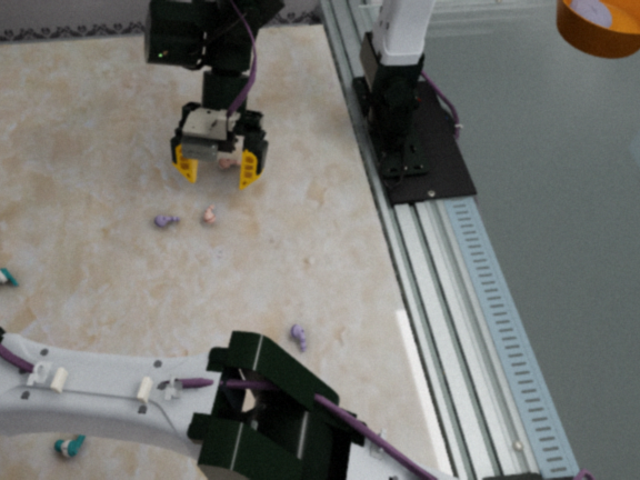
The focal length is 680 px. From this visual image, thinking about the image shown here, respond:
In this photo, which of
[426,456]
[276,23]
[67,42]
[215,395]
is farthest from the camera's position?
[276,23]

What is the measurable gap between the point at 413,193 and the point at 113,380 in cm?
58.4

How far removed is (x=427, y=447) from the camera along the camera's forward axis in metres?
0.745

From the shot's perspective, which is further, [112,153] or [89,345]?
[112,153]

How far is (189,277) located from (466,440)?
37.6cm

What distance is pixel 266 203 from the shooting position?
3.004 ft

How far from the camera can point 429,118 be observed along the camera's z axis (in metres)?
1.024

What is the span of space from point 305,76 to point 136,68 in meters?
0.264

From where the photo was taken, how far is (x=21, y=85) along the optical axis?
1005 mm

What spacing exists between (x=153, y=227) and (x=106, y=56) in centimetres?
34.8

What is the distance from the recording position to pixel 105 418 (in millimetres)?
433

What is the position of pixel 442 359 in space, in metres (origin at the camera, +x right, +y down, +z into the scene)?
(0.144, 0.140, 0.807)

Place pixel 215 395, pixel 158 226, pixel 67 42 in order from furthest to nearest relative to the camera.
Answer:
1. pixel 67 42
2. pixel 158 226
3. pixel 215 395

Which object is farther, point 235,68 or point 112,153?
point 112,153

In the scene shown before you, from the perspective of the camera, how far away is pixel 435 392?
782mm

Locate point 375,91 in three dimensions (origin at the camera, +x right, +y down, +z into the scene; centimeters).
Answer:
(7.2, -19.5, 89.6)

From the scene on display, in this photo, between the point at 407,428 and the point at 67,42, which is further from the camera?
the point at 67,42

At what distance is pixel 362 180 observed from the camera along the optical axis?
0.954m

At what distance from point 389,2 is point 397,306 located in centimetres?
36.5

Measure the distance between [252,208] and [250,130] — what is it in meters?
0.115

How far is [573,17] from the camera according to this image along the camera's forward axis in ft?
3.602

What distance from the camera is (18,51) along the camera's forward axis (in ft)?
3.431

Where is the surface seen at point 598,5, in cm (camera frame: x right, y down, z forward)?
(46.5, -39.3, 116.2)
